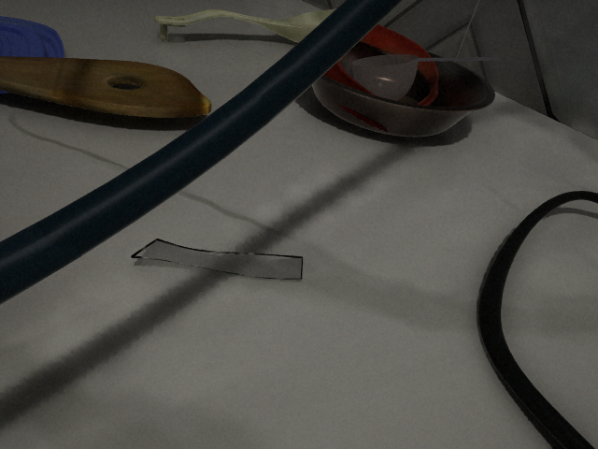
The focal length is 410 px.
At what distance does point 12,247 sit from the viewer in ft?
0.210

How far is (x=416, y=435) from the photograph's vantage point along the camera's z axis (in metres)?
0.114

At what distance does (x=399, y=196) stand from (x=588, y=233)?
99mm

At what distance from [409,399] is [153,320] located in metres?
0.082

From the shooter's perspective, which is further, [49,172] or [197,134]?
[49,172]

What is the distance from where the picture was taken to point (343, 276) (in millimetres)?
158

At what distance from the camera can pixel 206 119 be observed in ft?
0.267

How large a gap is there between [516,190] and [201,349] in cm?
19.7

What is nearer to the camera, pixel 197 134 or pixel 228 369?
pixel 197 134

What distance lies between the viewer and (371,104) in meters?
0.236

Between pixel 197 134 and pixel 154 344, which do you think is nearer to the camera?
pixel 197 134

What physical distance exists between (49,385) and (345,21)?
0.117 metres

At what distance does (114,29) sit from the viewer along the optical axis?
33.7 cm

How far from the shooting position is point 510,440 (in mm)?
117

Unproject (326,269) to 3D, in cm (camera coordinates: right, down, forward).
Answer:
(1.1, 1.8, 15.9)

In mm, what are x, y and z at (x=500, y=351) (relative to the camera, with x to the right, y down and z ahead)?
(66, 42, 135)

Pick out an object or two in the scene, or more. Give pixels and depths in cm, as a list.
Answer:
- cream plastic rice spoon (301, 25): 36.4 cm
- black power cord (495, 289): 15.7 cm
- wooden spatula (155, 84): 23.1 cm
- power cable (317, 52): 8.7 cm
- frosted measuring scoop (384, 75): 27.0 cm

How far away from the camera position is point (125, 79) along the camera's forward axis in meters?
0.235
